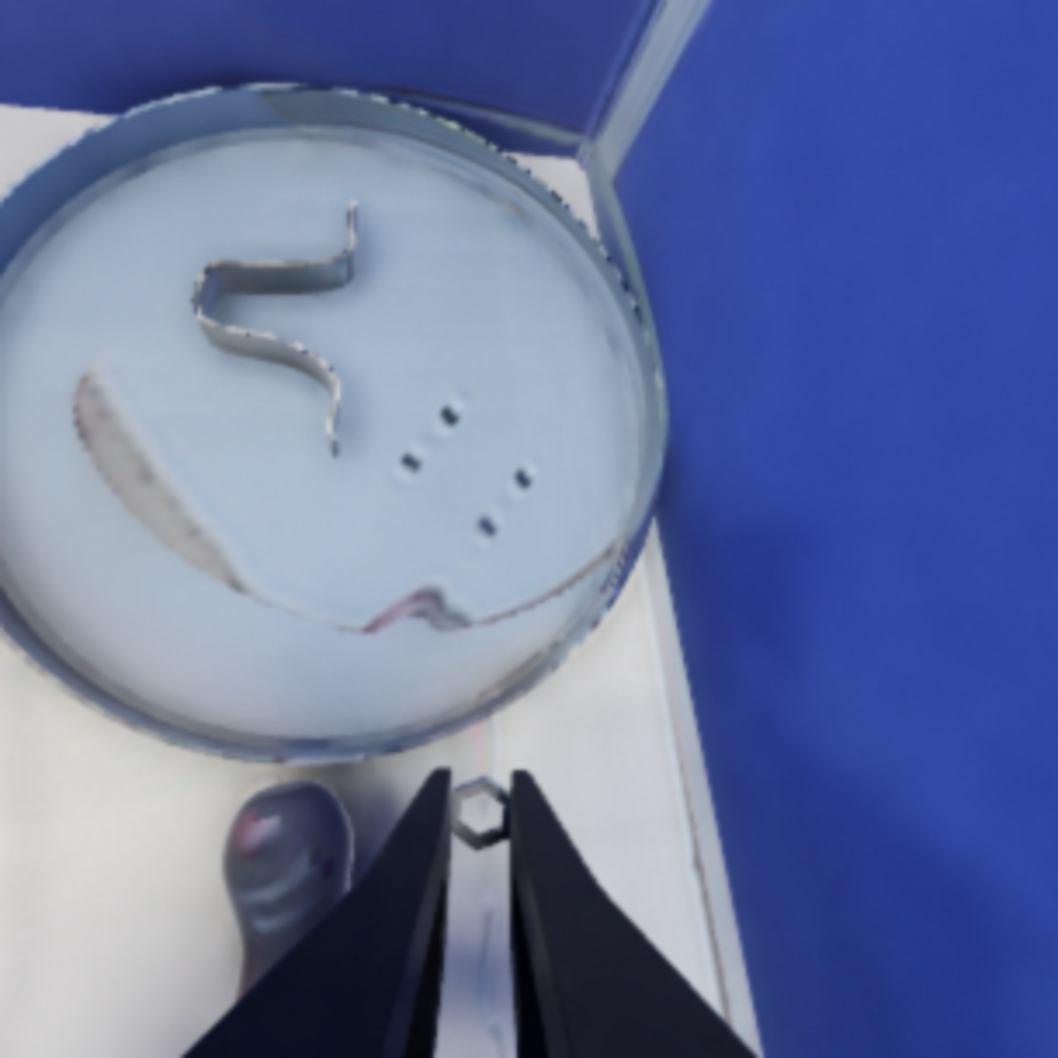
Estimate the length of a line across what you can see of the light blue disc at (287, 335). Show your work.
Real span ≈ 20.2 cm
Opposite edges: (287, 83), (287, 766)
Span in the image = 766 - 83 = 683 px
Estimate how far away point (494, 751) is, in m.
0.169
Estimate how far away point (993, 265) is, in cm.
9.1
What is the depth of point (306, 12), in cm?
16.2
